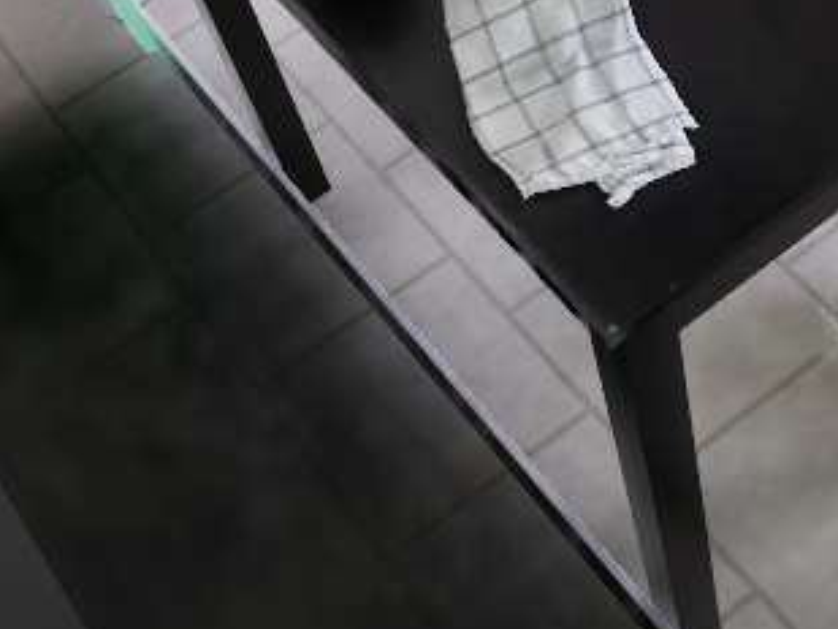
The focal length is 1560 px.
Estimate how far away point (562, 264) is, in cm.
112.8
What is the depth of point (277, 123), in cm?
199.7
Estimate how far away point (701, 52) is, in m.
1.215
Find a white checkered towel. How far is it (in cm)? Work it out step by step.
Location: (535, 69)
Opposite edges: (469, 118), (642, 38)
Size in the image = √((642 - 469)² + (118 - 38)²) = 191 px
Actual size ≈ 15.0 cm
Distance from the camera = focal length × actual size / size in the image = 1560 × 15.0 / 191 = 122.5 cm
